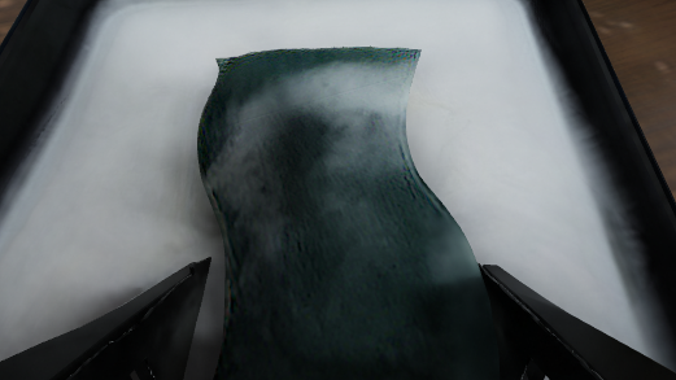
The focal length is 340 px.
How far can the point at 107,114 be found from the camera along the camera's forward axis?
0.12m

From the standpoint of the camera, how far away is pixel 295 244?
0.09 metres

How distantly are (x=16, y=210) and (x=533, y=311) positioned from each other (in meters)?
0.14

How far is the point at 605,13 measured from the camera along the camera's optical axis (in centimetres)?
16.6

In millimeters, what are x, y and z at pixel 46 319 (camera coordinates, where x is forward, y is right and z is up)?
(87, -72, -32)

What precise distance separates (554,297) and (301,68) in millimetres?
97

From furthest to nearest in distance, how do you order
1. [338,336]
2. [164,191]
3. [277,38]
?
[277,38] > [164,191] > [338,336]

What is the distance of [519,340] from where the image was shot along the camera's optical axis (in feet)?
0.22

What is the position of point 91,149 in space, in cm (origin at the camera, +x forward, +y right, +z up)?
(11.1, -7.8, 1.3)

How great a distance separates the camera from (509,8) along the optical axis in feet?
0.42

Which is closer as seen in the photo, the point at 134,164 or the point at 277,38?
the point at 134,164

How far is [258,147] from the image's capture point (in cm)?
9.8

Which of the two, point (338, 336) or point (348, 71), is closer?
point (338, 336)

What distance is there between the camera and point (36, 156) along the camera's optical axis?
0.11m

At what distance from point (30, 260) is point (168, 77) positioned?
0.07 meters

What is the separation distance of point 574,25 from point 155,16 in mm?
156

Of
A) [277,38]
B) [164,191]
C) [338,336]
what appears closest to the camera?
[338,336]

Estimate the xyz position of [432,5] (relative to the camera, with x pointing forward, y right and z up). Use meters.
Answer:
(0.130, 0.037, 0.072)

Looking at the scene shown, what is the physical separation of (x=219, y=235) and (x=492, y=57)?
10.9 cm

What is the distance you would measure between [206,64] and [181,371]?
10.2 cm

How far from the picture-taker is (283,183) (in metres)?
0.09

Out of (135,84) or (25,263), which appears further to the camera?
(135,84)

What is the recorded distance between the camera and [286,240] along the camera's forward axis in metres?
0.09
